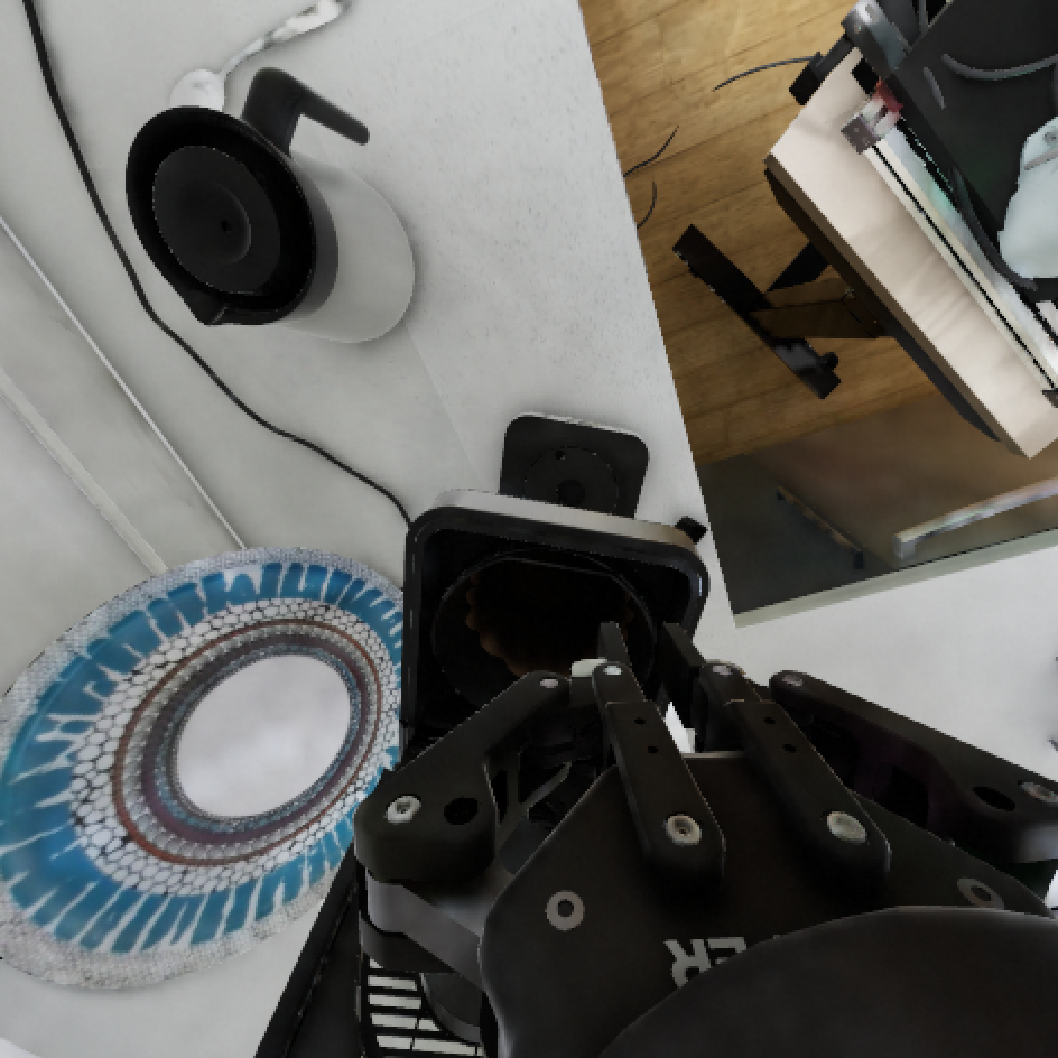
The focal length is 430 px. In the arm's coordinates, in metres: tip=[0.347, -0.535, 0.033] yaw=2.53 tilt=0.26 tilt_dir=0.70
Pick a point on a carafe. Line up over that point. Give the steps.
Carafe: pixel (359, 243)
Spot straight below the gripper: (620, 540)
Offset right in the image ~ -0.227 m
Offset up in the image ~ 0.173 m
Image right, in the arm's axes = (cos(yaw), sin(yaw)) = (cos(2.53), sin(2.53)) = (-0.819, 0.574)
Image up, in the arm's axes = (-sin(yaw), cos(yaw)) = (-0.574, -0.819)
Move = offset right * image right + offset up * image up = -0.227 * (-0.819, 0.574) + 0.173 * (-0.574, -0.819) = (0.087, -0.272) m
Target = tip + move = (0.347, -0.535) + (0.087, -0.272) = (0.434, -0.807) m
Distance to move = sqrt(0.087**2 + (-0.272)**2) = 0.286 m
Already lined up (within 0.02 m)? 0.286 >= 0.02, so no
